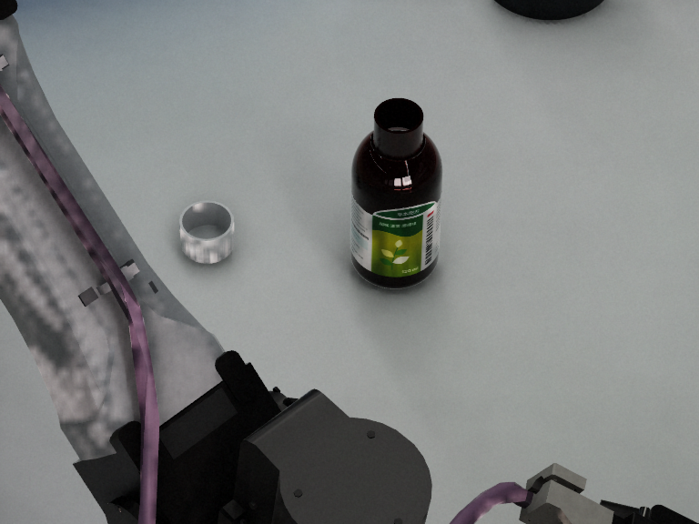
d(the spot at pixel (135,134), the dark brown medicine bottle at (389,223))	19cm
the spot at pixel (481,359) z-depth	150cm
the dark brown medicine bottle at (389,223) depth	148cm
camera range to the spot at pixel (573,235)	155cm
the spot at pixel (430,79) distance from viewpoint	163cm
